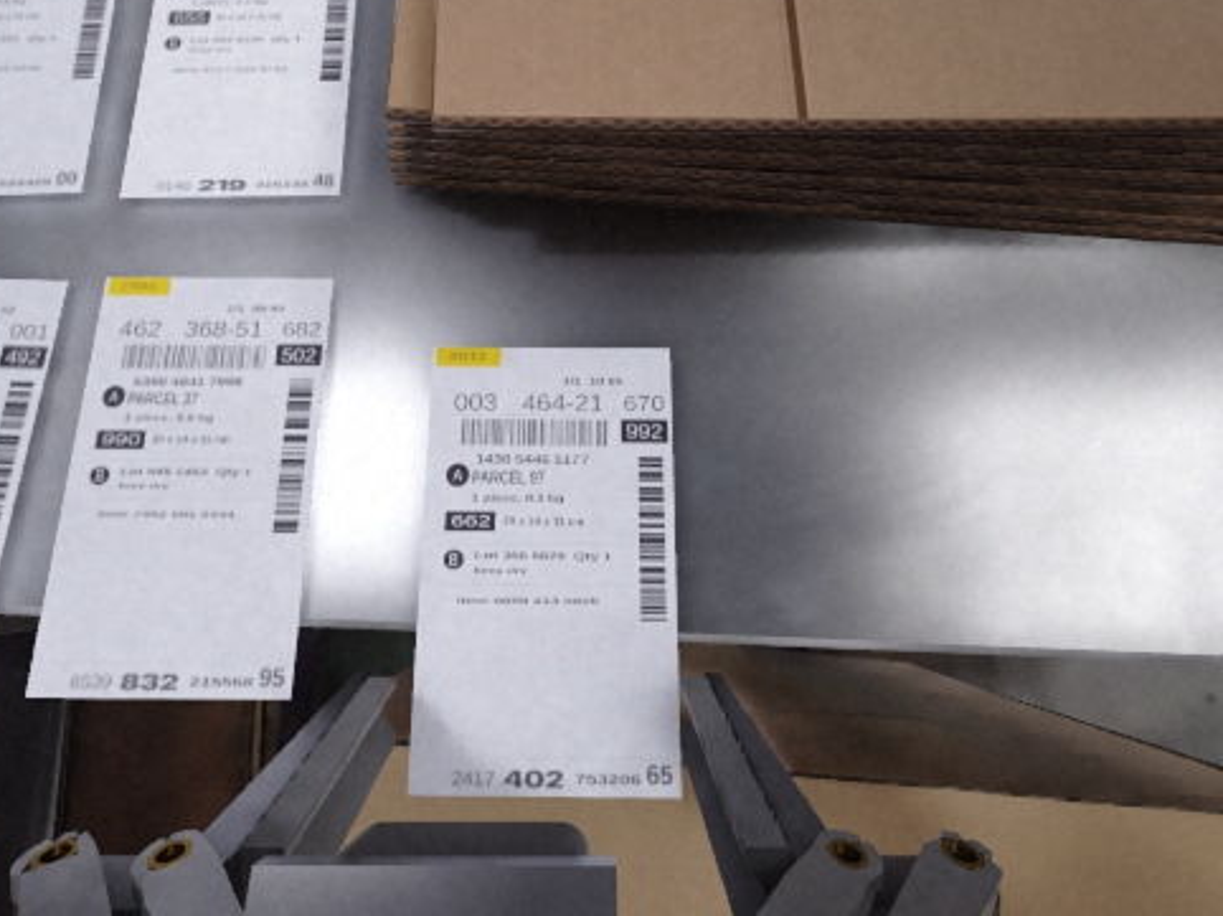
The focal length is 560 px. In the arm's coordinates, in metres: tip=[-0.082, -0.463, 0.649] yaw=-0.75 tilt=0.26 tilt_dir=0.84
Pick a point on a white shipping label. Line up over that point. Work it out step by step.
White shipping label: pixel (232, 46)
Going straight down, the gripper lands at: (568, 572)
Offset right in the picture ≈ -0.118 m
Offset up in the picture ≈ 0.224 m
Picture right, in the arm's axes = (cos(yaw), sin(yaw)) = (cos(-0.75), sin(-0.75)) = (0.732, -0.682)
Picture up, in the arm's axes = (-sin(yaw), cos(yaw)) = (0.682, 0.732)
Move = offset right * picture right + offset up * picture up = -0.118 * (0.732, -0.682) + 0.224 * (0.682, 0.732) = (0.066, 0.244) m
Goal = tip + move = (-0.082, -0.463) + (0.066, 0.244) = (-0.016, -0.219) m
Distance to move = sqrt(0.066^2 + 0.244^2) = 0.253 m
Lined up already (within 0.02 m)? 0.253 >= 0.02, so no
